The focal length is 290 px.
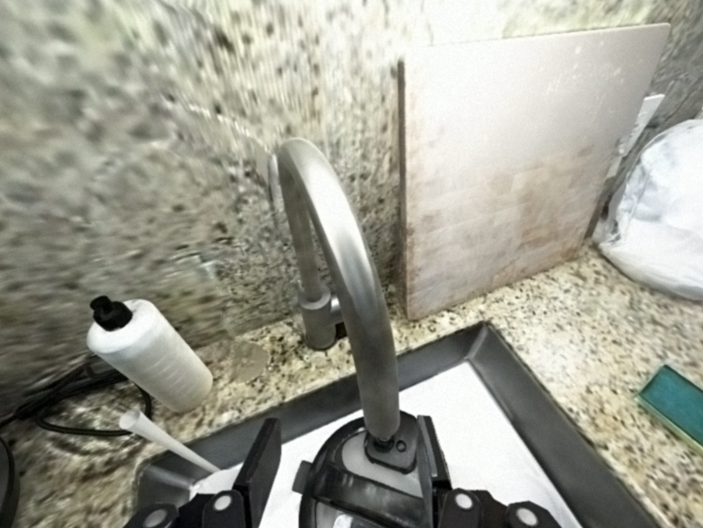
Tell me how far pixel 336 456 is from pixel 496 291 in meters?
0.373

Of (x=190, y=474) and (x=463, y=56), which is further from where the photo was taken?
(x=190, y=474)

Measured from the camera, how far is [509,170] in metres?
0.378

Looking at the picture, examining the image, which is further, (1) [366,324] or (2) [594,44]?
(2) [594,44]

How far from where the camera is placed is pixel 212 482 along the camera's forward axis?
11.4 centimetres

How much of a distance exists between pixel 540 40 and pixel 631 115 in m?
0.241

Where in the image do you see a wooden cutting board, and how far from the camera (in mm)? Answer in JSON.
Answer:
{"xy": [508, 206], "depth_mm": 414}

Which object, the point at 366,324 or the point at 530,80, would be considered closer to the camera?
the point at 366,324

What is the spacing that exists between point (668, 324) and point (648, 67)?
39.4cm

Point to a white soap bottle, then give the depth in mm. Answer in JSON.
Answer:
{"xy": [185, 379], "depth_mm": 371}

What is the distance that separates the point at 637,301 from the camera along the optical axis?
494 millimetres

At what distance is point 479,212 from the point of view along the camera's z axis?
0.400 metres

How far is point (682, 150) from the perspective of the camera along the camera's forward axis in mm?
418

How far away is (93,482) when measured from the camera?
37.0 cm

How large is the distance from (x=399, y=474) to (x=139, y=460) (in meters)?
0.334

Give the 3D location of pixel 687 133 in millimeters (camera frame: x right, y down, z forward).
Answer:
(550, -216, 434)

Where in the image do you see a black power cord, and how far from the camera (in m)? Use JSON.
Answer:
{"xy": [31, 409], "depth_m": 0.406}

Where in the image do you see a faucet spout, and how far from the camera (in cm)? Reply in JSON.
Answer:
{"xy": [376, 341], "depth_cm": 13.7}

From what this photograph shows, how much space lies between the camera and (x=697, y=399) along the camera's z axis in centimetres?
37.6

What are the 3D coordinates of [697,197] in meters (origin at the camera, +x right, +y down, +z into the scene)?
(0.505, -0.101, 0.397)

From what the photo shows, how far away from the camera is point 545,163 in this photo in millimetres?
393
